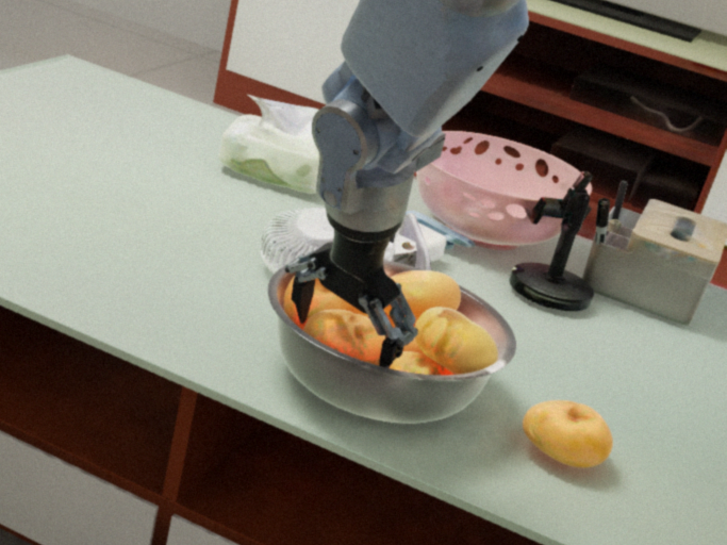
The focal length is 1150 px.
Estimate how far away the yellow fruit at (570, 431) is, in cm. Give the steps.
Real size ≈ 9.0 cm
Edge pixels: (532, 406), (607, 456)
Size in the image = √((607 - 532)² + (456 - 406)²) = 90 px
Distance = focal length · real size / size in the image = 1150 · 9.0 / 90 = 115.0 cm
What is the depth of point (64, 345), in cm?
154.2
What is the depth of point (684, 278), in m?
1.538
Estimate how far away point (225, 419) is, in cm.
134.0
